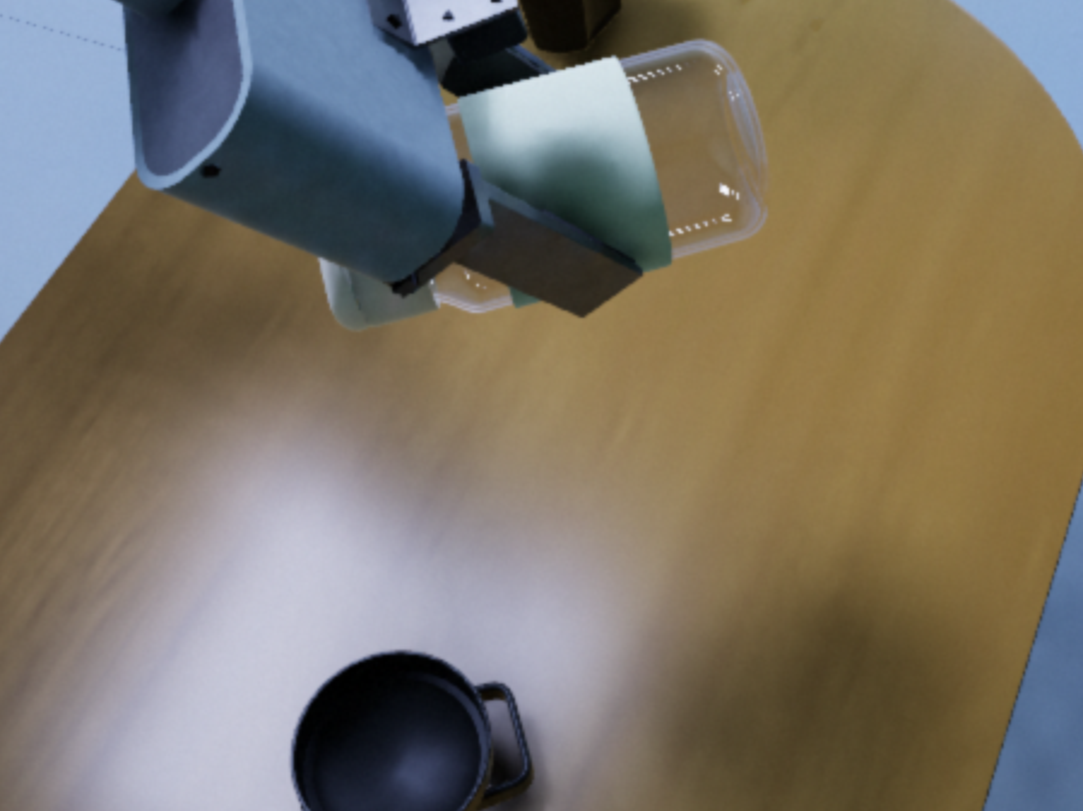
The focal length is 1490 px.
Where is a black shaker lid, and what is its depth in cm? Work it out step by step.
Pixel: (424, 761)
Edge pixels: (294, 782), (519, 720)
Size in pixels = √((519 − 294)² + (782 − 720)²) = 233 px
Actual size ≈ 10.4 cm
Distance = focal length × actual size / size in pixels = 1490 × 10.4 / 233 = 66.5 cm
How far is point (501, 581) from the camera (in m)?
0.76
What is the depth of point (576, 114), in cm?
52.1
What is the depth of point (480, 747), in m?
0.68
